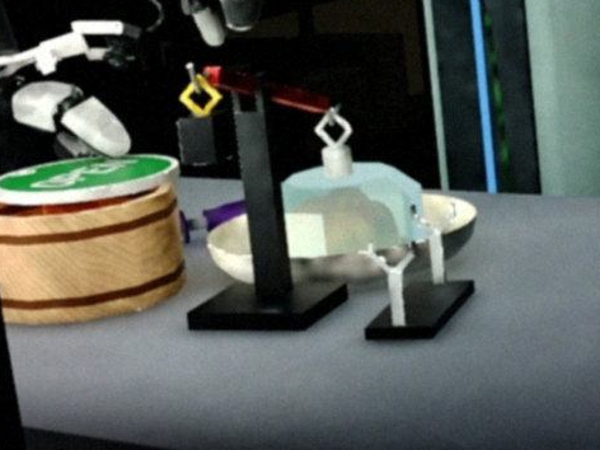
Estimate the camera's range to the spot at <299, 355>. Around 1.32 m.
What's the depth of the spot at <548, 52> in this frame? Around 1.93 m.
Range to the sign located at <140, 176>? Around 1.52 m.
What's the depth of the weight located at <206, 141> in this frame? Around 1.33 m.
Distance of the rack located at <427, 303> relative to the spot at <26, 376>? Around 0.26 m.
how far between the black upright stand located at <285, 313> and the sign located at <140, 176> Around 0.20 m.
